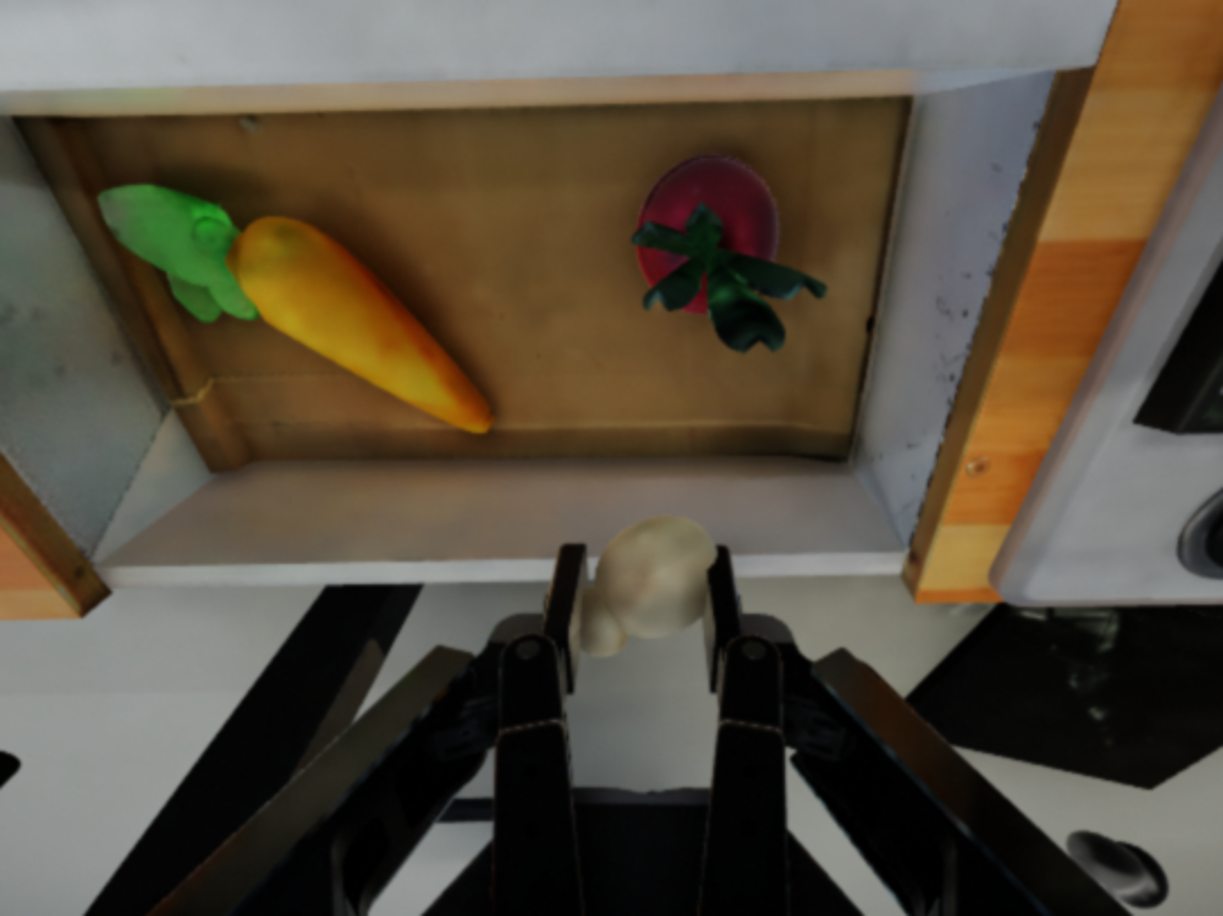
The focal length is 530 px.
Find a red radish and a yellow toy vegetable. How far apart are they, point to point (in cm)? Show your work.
Red radish: at (678, 238), depth ≈ 12.8 cm
Yellow toy vegetable: at (305, 287), depth ≈ 19.5 cm
Gap across the image ≈ 13.6 cm
Depth gap = 19.5 - 12.8 = 6.7 cm
Distance = sqrt(gap across the image^2 + depth gap^2) = sqrt(13.6^2 + 6.7^2) = 15.2 cm
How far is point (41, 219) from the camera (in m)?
0.196
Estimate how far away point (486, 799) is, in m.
1.304
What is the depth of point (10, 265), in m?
0.186
